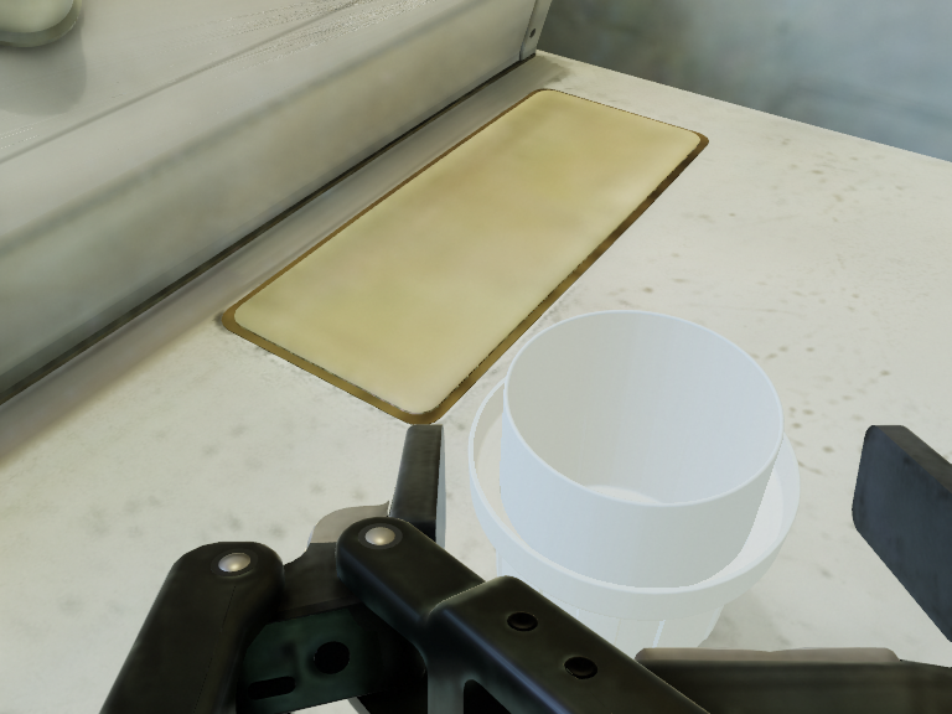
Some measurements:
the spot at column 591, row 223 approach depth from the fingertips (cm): 17.9
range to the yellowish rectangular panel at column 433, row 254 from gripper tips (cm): 16.6
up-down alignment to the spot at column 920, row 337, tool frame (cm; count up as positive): -1.6
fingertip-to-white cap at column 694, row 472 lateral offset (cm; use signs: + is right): +2.3
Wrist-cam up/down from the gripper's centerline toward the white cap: down
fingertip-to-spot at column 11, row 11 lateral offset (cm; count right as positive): -16.7
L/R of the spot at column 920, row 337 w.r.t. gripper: right
